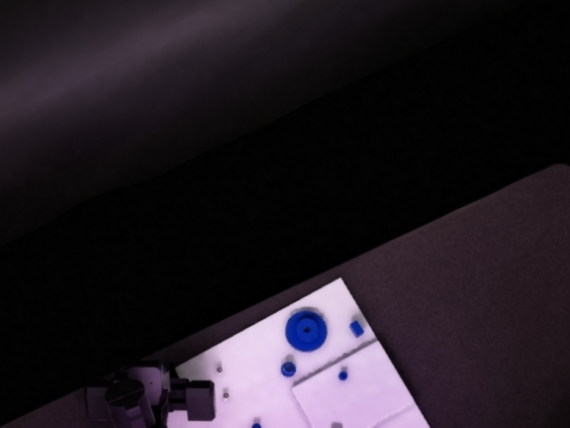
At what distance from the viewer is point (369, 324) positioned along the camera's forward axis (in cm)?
355.8

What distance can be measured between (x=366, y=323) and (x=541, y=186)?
0.348m

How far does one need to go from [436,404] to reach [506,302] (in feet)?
0.623

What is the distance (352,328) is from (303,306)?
8.5 centimetres

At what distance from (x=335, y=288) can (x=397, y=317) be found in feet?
0.331

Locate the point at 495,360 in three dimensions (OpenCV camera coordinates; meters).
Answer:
(0.312, 0.217, 3.555)

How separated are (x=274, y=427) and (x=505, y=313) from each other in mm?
389

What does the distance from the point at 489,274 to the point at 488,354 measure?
12.2 centimetres

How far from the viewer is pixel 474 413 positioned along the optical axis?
3.530 m

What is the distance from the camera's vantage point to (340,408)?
3.499m

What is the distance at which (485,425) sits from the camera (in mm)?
3526

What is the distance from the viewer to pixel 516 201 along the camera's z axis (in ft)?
11.900

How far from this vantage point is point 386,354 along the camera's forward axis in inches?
138.83

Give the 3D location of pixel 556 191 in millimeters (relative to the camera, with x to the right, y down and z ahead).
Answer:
(412, -34, 3636)

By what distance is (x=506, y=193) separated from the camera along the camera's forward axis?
11.908 feet

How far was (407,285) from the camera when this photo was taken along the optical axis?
3578mm

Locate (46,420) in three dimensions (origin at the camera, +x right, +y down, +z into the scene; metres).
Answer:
(-0.349, 0.301, 3.485)

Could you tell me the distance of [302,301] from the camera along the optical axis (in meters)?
3.554
